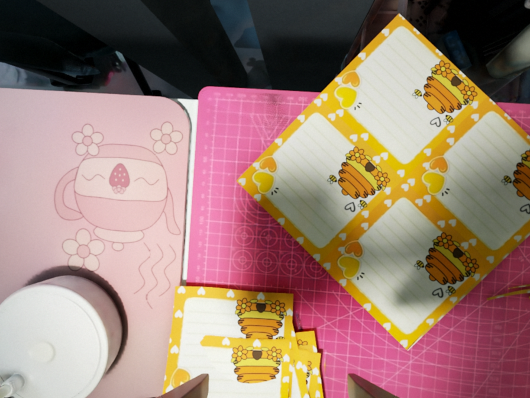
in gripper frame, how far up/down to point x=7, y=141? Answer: up: 14.7 cm
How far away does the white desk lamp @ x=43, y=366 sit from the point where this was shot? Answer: 19.6 cm
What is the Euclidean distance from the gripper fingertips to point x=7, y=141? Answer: 28.3 cm
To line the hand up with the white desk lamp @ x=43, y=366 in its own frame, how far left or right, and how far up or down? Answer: left: 18.0 cm and down: 2.8 cm
